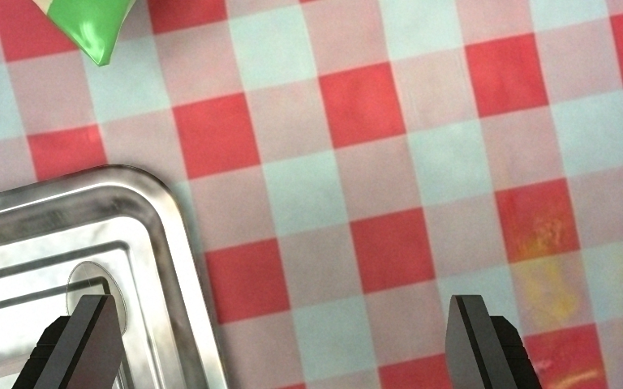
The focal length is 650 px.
Q1. Is pixel <151, 319> nearer the camera than pixel <78, 343> is? True or false?
A1. false

Q2. Is pixel <483, 340> nearer the camera than pixel <66, 275> is? True or false?
A2. true

Q3. Is pixel <475, 375> nearer the camera than pixel <22, 233> is? True or false?
A3. true

